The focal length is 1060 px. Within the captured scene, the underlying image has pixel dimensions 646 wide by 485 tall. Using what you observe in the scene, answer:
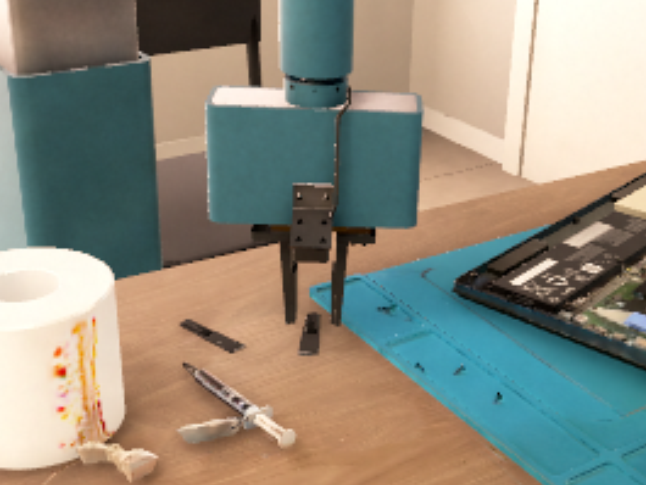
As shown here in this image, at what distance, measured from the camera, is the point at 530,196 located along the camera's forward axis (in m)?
1.030

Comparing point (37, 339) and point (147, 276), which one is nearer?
point (37, 339)

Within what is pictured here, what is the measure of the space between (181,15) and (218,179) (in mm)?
1174

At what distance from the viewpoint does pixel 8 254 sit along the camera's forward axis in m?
0.681

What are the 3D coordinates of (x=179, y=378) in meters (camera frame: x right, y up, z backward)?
(-0.097, -0.093, -0.729)

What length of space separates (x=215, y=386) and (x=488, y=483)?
192 mm

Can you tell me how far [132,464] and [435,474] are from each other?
0.177 m

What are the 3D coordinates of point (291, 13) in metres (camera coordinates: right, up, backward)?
(-0.019, 0.143, -0.667)

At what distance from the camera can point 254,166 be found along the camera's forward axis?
706 millimetres

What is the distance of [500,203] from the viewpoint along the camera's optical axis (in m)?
1.012

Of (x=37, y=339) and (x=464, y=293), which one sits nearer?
(x=37, y=339)

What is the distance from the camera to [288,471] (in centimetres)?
63.7

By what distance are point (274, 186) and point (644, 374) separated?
0.291 metres

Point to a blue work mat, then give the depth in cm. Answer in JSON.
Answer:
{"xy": [559, 398], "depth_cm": 70.2}

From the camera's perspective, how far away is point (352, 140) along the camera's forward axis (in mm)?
695

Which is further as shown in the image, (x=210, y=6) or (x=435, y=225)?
(x=210, y=6)

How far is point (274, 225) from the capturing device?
2.394ft

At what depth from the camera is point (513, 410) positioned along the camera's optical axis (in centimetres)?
69.0
